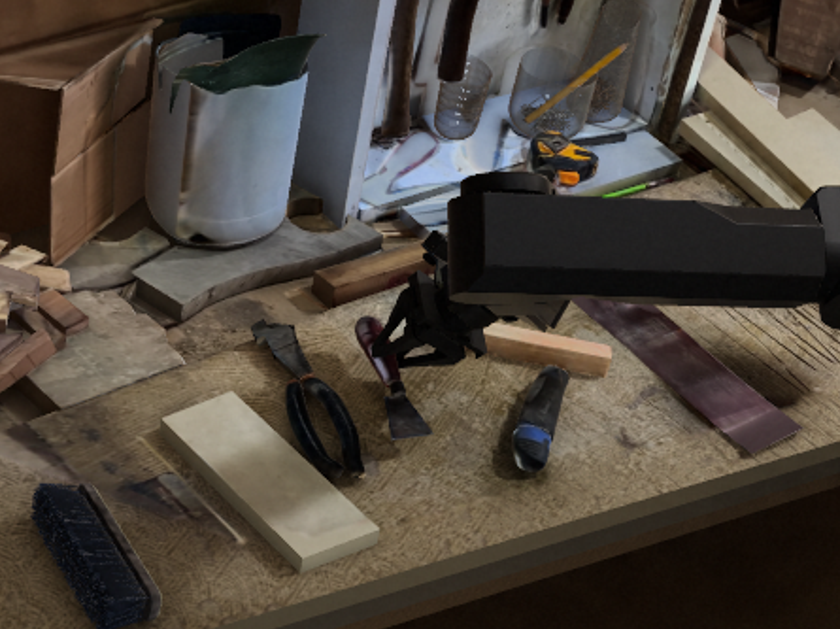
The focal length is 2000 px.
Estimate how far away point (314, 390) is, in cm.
212.4
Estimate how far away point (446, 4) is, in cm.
250.3
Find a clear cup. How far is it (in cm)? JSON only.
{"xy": [537, 93], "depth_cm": 255.6}
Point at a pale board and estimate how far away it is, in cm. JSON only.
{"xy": [293, 493], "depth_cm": 199.4}
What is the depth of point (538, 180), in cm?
173.9
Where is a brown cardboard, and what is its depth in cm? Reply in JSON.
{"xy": [108, 174], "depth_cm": 227.6}
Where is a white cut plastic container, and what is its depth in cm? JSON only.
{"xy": [191, 191], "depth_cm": 225.5}
